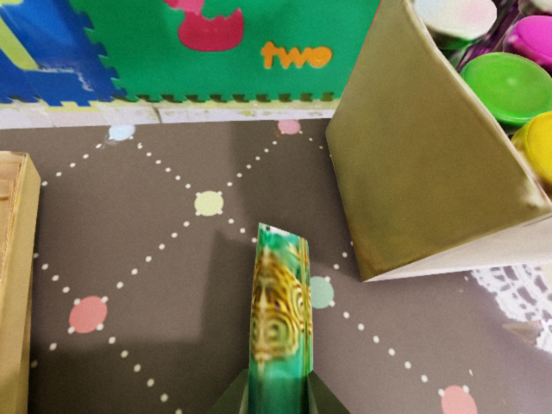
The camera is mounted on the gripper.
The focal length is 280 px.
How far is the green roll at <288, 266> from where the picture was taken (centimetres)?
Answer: 9.1
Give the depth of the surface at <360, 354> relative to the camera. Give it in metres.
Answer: 0.116
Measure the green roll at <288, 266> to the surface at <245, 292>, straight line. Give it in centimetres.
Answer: 4.1
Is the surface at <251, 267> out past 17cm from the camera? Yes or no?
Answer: no
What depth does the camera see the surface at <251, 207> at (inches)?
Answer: 5.6
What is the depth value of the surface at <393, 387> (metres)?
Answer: 0.112
